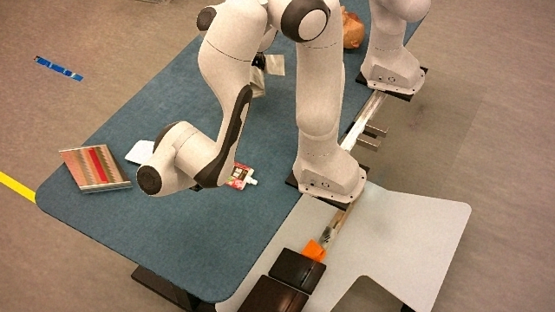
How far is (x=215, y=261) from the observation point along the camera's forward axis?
1.49 metres

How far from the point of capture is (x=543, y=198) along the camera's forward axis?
2.49 metres

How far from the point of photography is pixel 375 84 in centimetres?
188.0

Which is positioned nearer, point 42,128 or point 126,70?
point 42,128

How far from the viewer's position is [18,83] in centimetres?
299.9

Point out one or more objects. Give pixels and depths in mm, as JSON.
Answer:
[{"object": "small orange block", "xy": [312, 250], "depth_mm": 2093}]

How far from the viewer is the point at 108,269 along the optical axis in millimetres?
2296

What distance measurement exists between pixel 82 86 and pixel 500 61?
7.611 ft

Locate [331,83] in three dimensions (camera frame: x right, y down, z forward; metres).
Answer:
(0.129, -0.172, 1.298)

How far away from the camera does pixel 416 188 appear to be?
8.296ft

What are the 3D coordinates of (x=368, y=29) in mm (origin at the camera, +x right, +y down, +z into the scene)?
(347, -484, 2089)

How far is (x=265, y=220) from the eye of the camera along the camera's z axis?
5.144ft

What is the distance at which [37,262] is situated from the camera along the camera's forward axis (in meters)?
2.32

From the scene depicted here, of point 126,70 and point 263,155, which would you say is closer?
point 263,155

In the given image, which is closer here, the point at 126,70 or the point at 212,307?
the point at 212,307

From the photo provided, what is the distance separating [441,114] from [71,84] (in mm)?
1993

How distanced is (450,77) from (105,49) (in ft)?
6.44

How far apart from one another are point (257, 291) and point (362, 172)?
0.67 metres
